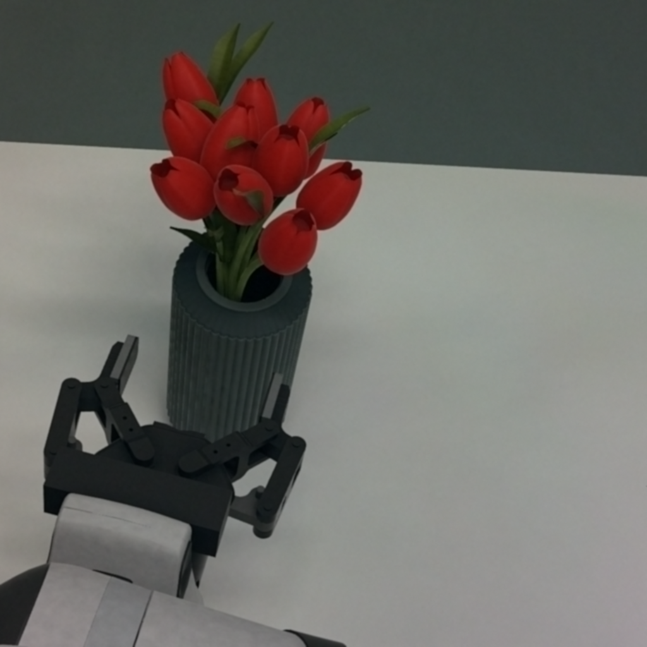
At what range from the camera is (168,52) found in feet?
7.281

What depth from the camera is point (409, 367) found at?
106.7 cm

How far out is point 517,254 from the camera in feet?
3.749

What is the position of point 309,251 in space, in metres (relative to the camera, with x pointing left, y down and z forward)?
(0.008, -0.042, 0.751)

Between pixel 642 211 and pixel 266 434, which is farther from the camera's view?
pixel 642 211

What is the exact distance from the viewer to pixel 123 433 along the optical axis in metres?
0.729

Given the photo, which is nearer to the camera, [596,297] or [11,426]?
[11,426]

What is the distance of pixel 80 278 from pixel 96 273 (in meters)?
0.014

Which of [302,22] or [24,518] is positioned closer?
[24,518]

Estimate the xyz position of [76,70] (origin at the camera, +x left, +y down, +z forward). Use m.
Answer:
(0.420, -0.429, 2.172)

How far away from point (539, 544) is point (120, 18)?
1.530 metres

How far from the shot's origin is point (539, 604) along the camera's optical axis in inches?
38.24

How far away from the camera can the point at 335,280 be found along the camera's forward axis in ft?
3.618

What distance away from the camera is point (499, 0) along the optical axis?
2.391m

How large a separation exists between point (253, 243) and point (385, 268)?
0.966 feet

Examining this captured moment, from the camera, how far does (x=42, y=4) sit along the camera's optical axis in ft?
7.350

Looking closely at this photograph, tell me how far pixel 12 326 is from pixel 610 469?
1.640 feet

